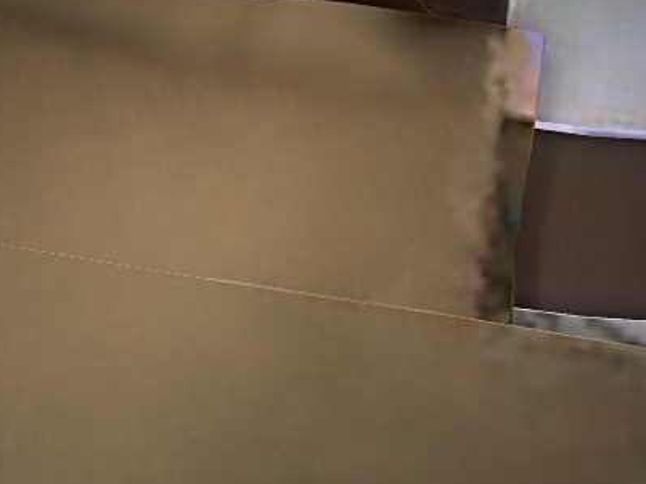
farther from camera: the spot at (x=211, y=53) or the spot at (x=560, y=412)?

That would be the spot at (x=211, y=53).

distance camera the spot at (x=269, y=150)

Maybe 38.2 centimeters.

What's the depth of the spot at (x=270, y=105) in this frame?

Its depth is about 39.1 centimeters.

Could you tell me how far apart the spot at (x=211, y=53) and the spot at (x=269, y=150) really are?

Roughly 4.1 centimeters in a straight line.

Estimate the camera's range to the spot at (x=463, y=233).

Its depth is about 36.7 centimeters.

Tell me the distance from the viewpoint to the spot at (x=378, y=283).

About 35.7 centimeters.

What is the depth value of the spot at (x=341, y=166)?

37.9 centimeters from the camera.

